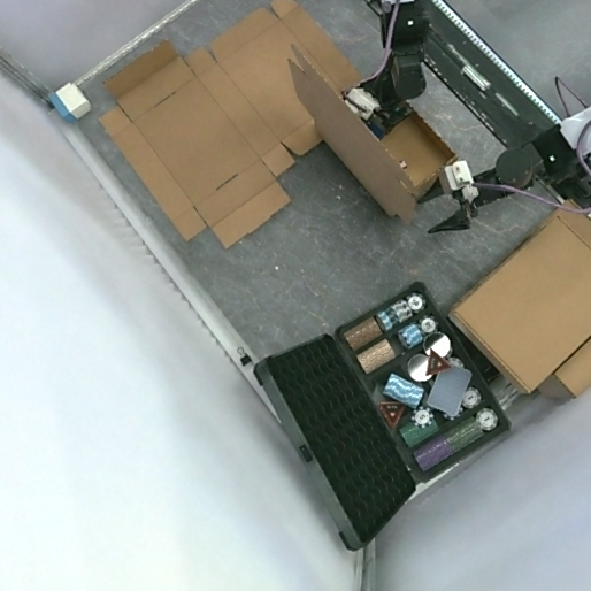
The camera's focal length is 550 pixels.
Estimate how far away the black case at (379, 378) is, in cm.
102.9
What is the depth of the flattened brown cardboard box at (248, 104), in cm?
125.1
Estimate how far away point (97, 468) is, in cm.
43.7
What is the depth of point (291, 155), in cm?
121.6
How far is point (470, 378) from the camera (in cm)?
104.7
